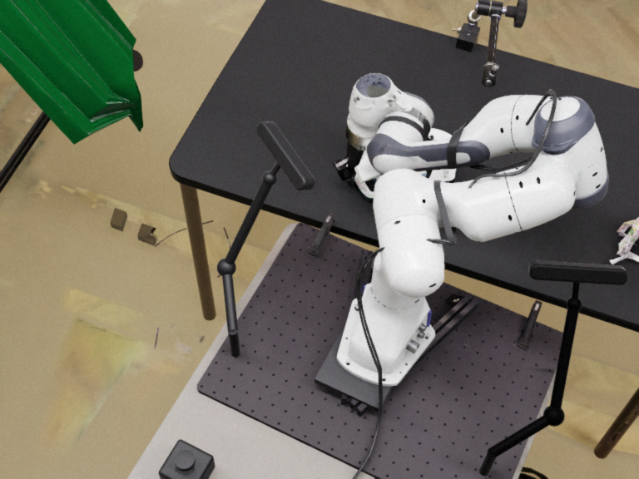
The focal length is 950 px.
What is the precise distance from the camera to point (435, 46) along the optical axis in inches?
98.50

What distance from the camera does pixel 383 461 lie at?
1871mm

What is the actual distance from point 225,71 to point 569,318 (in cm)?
114.5

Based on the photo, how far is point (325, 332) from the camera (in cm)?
202.6

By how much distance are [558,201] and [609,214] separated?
2.152ft

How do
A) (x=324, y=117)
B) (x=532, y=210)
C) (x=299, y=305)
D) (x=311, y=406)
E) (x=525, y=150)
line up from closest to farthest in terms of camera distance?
(x=532, y=210), (x=525, y=150), (x=311, y=406), (x=299, y=305), (x=324, y=117)

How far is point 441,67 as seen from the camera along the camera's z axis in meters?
2.46

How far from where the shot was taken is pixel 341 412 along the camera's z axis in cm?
192.5

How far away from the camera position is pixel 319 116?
2.36 metres

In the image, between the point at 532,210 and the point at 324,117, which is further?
the point at 324,117

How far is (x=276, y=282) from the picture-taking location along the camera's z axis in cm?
209.3

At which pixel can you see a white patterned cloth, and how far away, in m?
(626, 254), 2.145 m

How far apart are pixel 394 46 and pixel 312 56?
0.22 m

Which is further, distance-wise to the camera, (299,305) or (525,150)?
(299,305)

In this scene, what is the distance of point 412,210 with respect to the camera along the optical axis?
5.504 feet

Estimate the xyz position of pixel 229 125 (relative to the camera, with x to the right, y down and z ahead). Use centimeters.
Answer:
(-22.3, -28.2, 233.9)

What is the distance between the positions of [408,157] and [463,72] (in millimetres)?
659

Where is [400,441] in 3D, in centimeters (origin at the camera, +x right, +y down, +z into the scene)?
(16.2, 40.3, 189.4)
